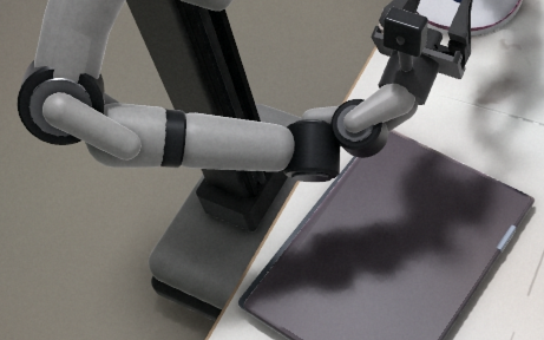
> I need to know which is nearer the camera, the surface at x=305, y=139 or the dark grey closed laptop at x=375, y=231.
the surface at x=305, y=139
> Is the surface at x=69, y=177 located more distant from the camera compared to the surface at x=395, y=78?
yes
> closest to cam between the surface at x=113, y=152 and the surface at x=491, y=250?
the surface at x=113, y=152
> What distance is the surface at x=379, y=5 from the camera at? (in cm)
240.6 centimetres
